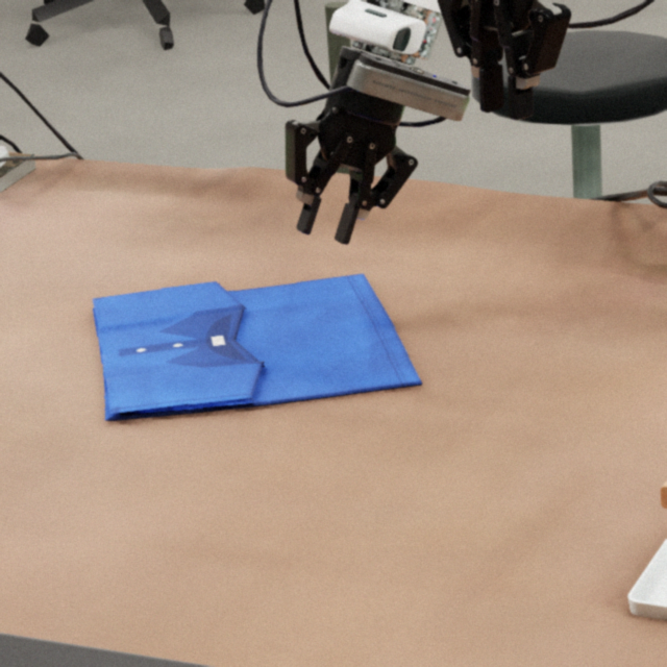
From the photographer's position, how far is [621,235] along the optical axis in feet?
8.49

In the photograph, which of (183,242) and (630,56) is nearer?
(183,242)

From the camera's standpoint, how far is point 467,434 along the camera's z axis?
7.062 ft

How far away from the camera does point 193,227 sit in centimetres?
270.4

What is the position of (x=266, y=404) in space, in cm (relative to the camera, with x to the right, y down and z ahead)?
(-6.2, 6.6, 223.6)

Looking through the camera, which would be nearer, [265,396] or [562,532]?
[562,532]

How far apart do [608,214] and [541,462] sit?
62.3 centimetres

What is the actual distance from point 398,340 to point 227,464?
0.955 feet

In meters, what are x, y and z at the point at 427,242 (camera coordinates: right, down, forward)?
(0.102, -0.098, 2.609)

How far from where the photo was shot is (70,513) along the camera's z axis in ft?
6.76

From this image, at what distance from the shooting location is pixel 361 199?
234.6 cm

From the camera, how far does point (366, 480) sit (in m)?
2.08

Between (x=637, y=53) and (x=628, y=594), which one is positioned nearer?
(x=628, y=594)

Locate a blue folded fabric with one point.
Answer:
(187, 362)

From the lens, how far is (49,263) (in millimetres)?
2631

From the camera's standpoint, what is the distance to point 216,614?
1.88 meters

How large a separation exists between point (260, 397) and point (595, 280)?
42.0 cm

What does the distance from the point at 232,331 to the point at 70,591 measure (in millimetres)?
513
